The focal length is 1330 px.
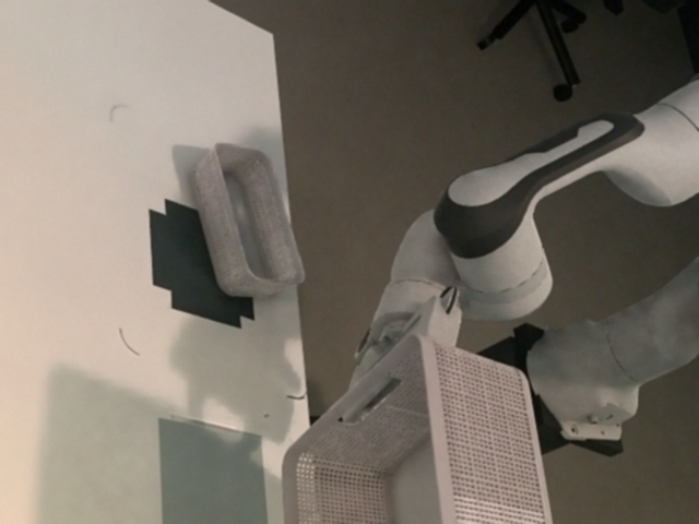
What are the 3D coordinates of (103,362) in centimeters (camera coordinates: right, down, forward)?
(-25.8, 10.6, 139.7)

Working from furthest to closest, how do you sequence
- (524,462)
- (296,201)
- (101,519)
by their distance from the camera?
(296,201) → (101,519) → (524,462)

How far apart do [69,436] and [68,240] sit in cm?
22.6

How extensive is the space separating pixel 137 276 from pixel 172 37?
379 mm

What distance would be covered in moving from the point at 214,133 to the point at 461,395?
63.5 centimetres

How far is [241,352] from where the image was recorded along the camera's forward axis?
61.15 inches

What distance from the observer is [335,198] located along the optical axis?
3.124 meters

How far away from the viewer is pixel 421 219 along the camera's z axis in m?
1.531

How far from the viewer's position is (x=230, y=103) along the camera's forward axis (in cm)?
173.9

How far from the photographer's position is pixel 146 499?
1.361m

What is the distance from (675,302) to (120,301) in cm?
84.9

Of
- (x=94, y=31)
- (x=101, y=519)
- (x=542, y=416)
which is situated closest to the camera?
(x=101, y=519)

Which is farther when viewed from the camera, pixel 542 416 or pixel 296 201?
pixel 296 201

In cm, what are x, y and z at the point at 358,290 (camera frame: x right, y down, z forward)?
(2.1, 6.6, 303.5)

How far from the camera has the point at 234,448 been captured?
147.9 cm

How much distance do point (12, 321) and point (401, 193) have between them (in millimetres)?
2059

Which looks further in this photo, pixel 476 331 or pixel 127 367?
pixel 476 331

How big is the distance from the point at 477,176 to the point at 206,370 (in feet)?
1.234

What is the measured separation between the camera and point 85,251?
1447 mm

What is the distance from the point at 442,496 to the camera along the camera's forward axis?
3.648 feet

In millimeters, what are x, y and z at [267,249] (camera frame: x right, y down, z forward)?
(-101, -15, 1640)

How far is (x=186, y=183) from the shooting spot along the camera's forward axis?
1609 mm

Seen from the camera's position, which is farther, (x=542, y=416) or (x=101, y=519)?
(x=542, y=416)
